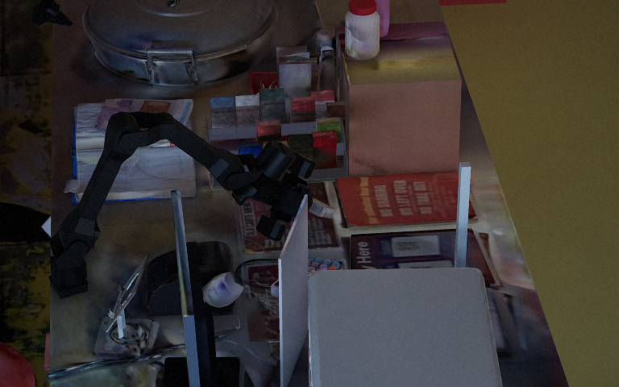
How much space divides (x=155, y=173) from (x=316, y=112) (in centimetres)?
39.2

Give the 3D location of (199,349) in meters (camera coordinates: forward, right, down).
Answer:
(3.823, -0.201, 0.285)

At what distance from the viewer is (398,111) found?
465.9 cm

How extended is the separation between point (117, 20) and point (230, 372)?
1.364 meters

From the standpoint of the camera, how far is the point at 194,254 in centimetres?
399.0

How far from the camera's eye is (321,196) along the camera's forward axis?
466.9cm

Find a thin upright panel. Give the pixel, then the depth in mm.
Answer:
(192, 302), 3728 mm

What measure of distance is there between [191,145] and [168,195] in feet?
1.447

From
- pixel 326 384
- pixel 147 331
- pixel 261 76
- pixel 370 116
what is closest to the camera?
pixel 326 384

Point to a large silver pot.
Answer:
(119, 61)

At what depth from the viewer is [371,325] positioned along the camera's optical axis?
3548 millimetres

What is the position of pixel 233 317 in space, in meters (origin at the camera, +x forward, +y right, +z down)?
(4.264, -0.155, 0.252)

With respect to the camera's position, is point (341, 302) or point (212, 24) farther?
point (212, 24)

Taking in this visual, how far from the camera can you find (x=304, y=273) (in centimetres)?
409.8

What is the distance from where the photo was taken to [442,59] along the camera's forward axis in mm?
4713

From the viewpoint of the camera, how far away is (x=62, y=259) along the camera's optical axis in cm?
427.4

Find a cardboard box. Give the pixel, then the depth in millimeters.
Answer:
[410, 126], 4682 millimeters

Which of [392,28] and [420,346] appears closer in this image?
[420,346]

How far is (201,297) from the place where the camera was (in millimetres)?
3863

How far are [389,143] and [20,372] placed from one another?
3.163 feet
